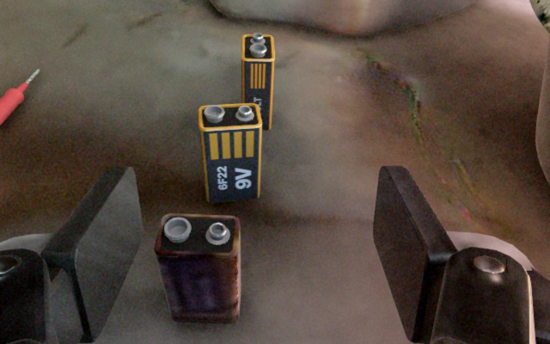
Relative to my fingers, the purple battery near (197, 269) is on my left.
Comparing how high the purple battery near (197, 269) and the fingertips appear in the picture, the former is lower.
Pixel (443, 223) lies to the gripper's right.
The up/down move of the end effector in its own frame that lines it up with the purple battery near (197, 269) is 3.4 centimetres down.
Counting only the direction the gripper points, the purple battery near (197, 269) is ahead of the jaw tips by 1.0 centimetres.
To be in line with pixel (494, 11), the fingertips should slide 18.9 centimetres right.
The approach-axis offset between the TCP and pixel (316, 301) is 3.3 centimetres.
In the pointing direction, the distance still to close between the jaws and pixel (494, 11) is 29.1 centimetres.
